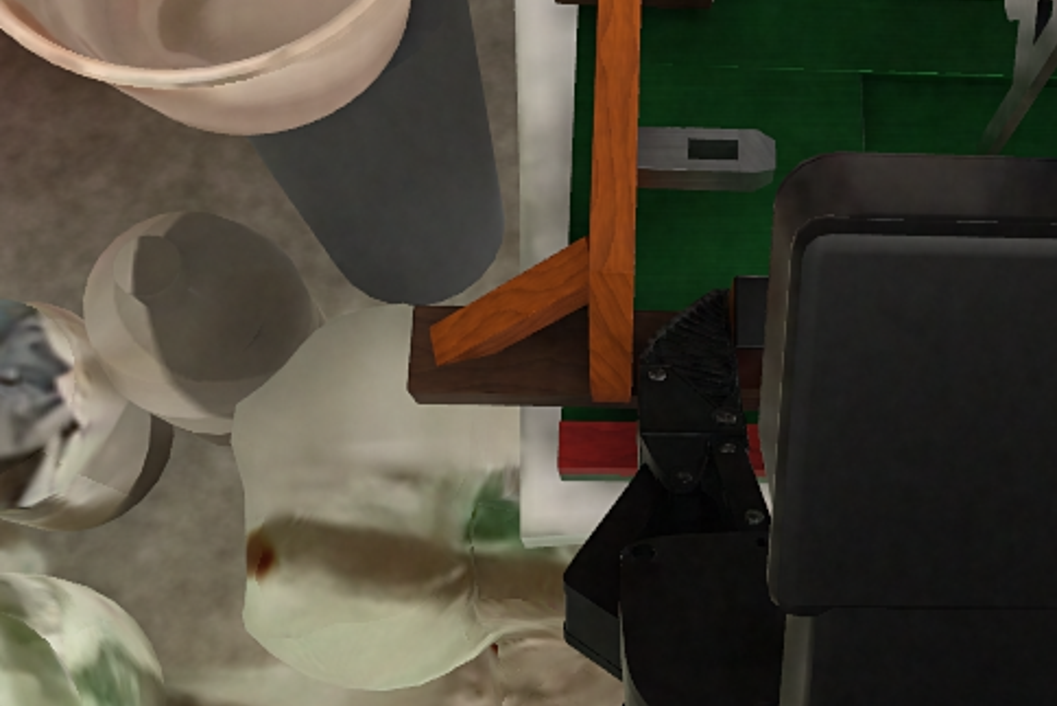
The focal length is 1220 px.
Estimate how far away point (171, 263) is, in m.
0.942
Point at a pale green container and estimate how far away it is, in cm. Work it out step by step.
Pixel: (333, 503)
Edges: (375, 306), (375, 690)
Size in pixels = 690 - 306 = 384 px
True size ≈ 29.2 cm
Distance = focal length · true size / size in pixels = 1220 · 29.2 / 384 = 92.8 cm
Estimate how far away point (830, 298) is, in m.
0.116
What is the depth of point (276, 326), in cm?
102.0
